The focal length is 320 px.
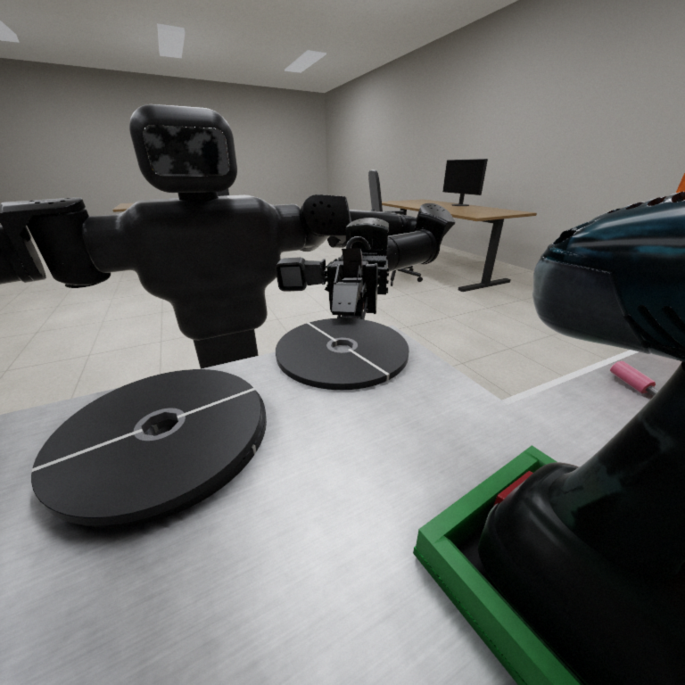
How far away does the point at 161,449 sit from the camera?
0.680 feet

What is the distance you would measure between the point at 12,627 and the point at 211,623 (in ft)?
0.279

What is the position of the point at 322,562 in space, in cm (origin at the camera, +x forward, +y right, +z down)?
(16.0, -1.0, 11.0)

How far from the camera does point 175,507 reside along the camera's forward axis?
0.181 meters

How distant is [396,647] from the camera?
0.432 ft

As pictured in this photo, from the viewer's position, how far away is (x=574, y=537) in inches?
4.59

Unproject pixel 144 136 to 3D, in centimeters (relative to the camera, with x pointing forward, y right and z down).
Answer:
(46.1, -28.4, -29.5)

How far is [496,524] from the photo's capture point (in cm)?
13.8

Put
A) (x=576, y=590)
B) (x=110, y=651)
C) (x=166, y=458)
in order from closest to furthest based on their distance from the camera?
(x=576, y=590) → (x=110, y=651) → (x=166, y=458)

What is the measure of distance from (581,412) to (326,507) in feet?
0.706

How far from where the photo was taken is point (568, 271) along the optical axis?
0.093 metres

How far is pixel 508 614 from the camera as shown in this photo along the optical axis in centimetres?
12.3

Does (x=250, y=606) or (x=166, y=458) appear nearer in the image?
(x=250, y=606)

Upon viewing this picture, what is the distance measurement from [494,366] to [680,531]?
7.185 ft

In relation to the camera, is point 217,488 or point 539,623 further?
point 217,488

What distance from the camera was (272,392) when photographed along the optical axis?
28.2cm

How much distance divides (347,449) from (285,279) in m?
0.383
